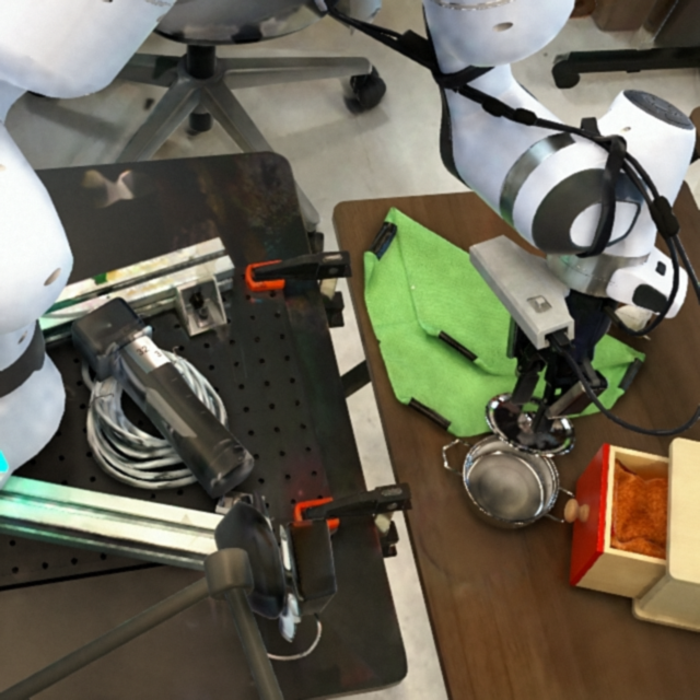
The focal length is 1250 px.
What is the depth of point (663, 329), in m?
1.408
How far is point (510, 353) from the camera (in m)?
1.269
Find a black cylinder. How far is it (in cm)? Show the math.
Location: (136, 356)
Opposite edges: (89, 312), (189, 483)
Size in pixels = sqrt((189 - 89)**2 + (483 - 312)**2) = 198 px
Real size ~ 18.2 cm
Distance from the camera = focal length * real size / size in pixels = 1250 * 18.2 / 198 = 114.9 cm
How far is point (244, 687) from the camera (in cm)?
106.8
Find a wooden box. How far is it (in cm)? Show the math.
Location: (619, 571)
Opposite edges: (632, 450), (632, 614)
Size in pixels = 614 - 450 = 164 px
Real size ~ 16.3 cm
Distance from the camera = focal length * real size / size in pixels = 1250 * 16.3 / 164 = 124.2 cm
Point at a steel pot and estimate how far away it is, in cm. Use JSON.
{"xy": [501, 482], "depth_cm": 127.7}
